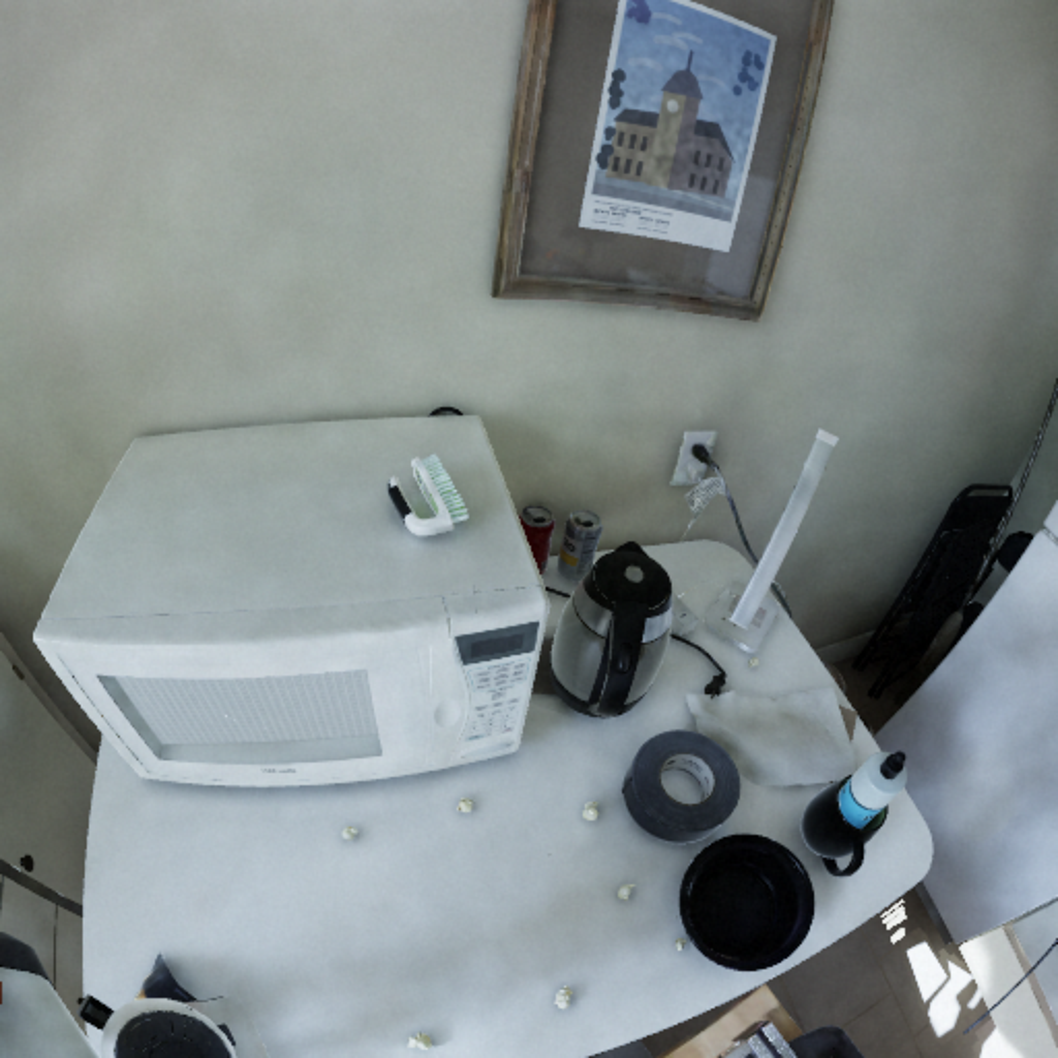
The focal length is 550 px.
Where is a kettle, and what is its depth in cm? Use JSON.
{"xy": [618, 670], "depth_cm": 61.6}
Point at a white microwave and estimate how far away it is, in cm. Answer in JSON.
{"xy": [397, 649], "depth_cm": 48.0}
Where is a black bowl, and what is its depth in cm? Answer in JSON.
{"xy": [769, 895], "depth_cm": 55.6}
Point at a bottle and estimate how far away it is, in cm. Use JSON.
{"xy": [870, 802], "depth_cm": 51.1}
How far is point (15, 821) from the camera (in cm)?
63.4
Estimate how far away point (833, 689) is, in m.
0.844
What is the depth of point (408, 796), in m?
0.637
